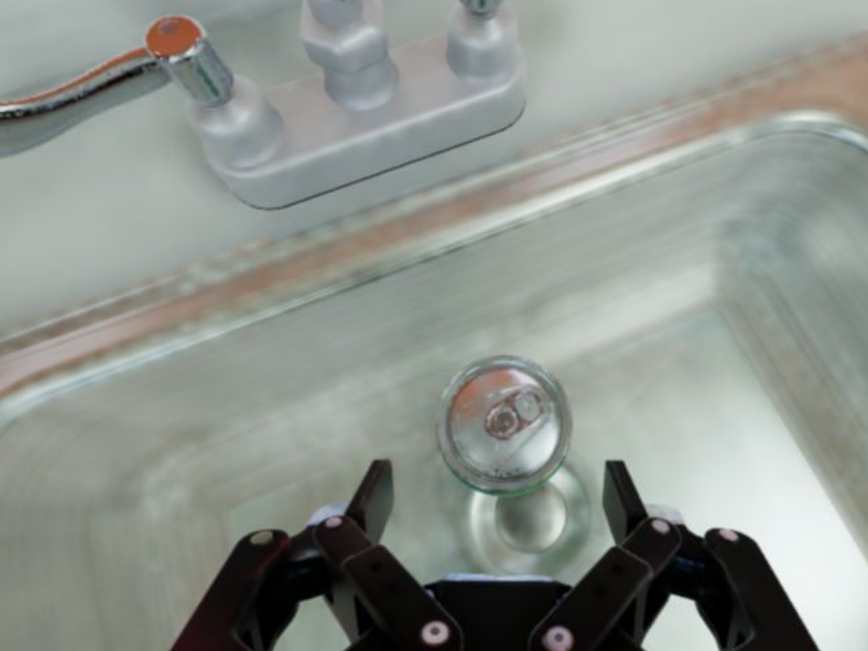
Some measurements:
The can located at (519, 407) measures five centimetres across.
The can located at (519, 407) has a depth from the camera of nineteen centimetres.
